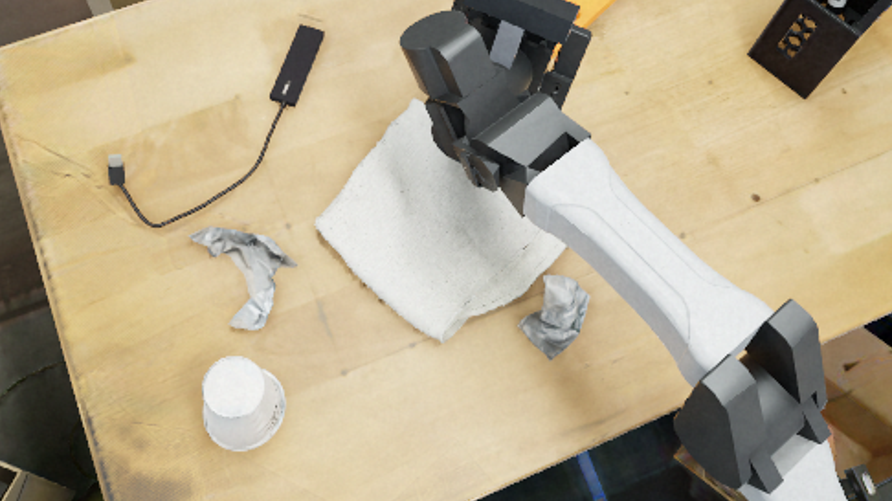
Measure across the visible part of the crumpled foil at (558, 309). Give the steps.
Actual size: about 7.2 cm
Endpoints: (538, 348), (574, 280)
Size in pixels = sqrt((574 - 538)^2 + (348 - 280)^2) = 77 px
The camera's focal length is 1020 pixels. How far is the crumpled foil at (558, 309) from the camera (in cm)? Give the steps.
Distance from the camera = focal length * actual size / size in pixels = 1020 * 7.2 / 77 = 95.4 cm
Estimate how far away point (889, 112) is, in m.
1.086
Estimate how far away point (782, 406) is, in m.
0.714
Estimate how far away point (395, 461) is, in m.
0.911
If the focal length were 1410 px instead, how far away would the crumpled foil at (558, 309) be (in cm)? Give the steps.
Distance from the camera = focal length * actual size / size in pixels = 1410 * 7.2 / 77 = 131.8 cm
